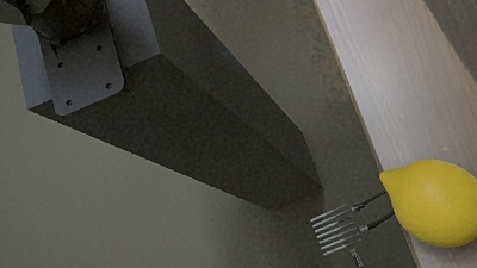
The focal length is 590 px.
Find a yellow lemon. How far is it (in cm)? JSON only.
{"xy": [422, 194], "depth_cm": 40.9}
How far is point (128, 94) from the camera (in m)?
0.603
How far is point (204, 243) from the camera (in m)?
1.373
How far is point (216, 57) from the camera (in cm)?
78.8
